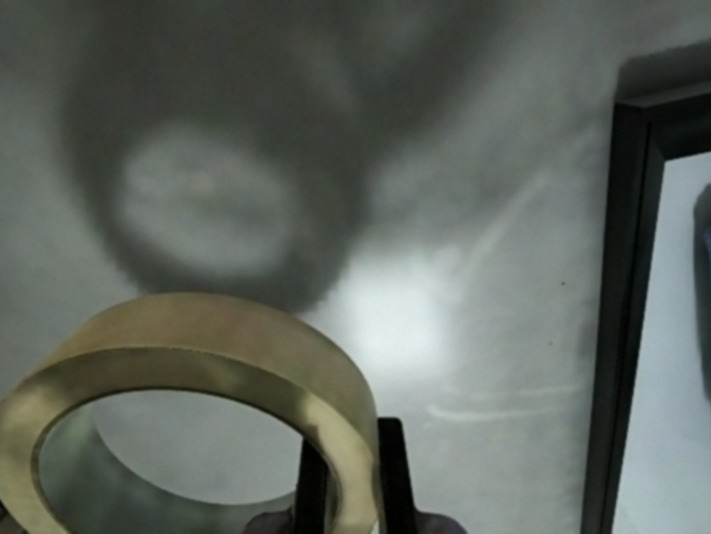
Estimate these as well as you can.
Please report the distance between the lens and the point at column 396, row 457. Tell me briefly.
=> 101 millimetres.
What's the depth to the point at column 587, row 506? Answer in a sentence.
=> It's 233 millimetres away.
What's the z-distance of the point at column 543, row 158 from the camera? Answer in a sentence.
=> It's 144 millimetres away.
